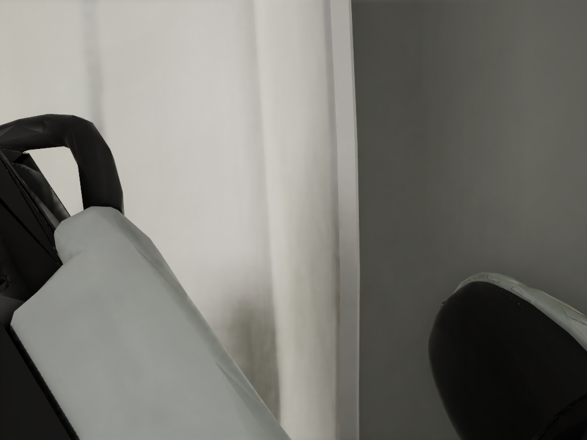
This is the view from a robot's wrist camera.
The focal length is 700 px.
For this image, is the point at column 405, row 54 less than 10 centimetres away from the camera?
No
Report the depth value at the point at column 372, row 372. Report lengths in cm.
Approximately 19.5 centimetres.
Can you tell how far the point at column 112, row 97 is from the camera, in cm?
That's 18.4 centimetres.
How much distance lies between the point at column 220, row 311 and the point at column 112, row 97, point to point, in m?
roughly 0.064 metres
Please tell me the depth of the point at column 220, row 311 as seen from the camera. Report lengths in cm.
19.1 centimetres or so.
